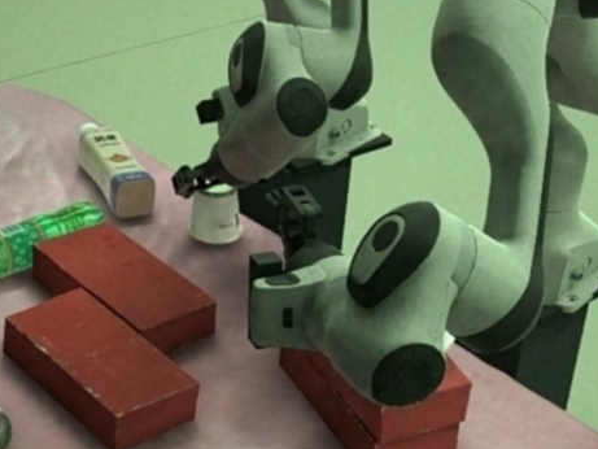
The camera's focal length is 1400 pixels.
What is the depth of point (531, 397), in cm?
172.5
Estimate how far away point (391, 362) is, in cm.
120.8
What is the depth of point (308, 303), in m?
1.316
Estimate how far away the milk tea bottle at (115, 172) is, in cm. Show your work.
Actual size: about 6.5 cm
Edges: (98, 184), (134, 159)
Size in pixels = sqrt((134 - 98)^2 + (184 - 159)^2) = 44 px
Depth = focal length * actual size / size in pixels = 1400 * 6.5 / 44 = 206.8 cm
